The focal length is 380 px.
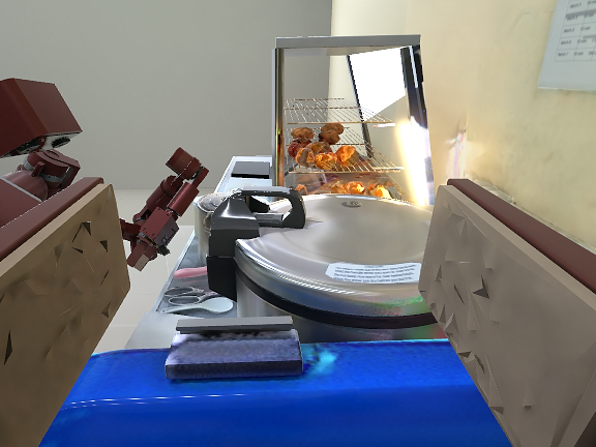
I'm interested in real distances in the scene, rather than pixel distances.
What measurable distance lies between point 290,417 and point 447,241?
6.6 centimetres

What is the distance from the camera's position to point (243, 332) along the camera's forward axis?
0.375 ft

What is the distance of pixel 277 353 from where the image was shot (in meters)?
0.106

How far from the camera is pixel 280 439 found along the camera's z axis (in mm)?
100

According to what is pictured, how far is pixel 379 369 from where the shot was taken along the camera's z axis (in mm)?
111

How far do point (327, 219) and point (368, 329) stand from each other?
0.224m

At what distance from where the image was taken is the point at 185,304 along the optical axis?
3.059ft

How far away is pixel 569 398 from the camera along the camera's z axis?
0.039 metres

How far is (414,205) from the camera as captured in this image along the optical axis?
71.7cm

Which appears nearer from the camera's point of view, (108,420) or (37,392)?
(37,392)

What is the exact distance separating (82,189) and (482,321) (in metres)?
0.063

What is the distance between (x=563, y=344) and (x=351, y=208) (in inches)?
25.44

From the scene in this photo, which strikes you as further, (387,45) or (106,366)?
(387,45)

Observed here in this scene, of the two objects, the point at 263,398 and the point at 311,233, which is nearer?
the point at 263,398

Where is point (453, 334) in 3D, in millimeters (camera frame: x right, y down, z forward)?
(25, 18, 63)

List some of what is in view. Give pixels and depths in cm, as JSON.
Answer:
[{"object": "black box", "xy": [259, 174], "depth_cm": 203.7}, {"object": "grey scissors", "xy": [187, 296], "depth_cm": 96.5}]

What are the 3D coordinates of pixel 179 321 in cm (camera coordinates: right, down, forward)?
(-3.5, 2.9, 10.9)

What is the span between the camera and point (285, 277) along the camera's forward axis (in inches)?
18.21
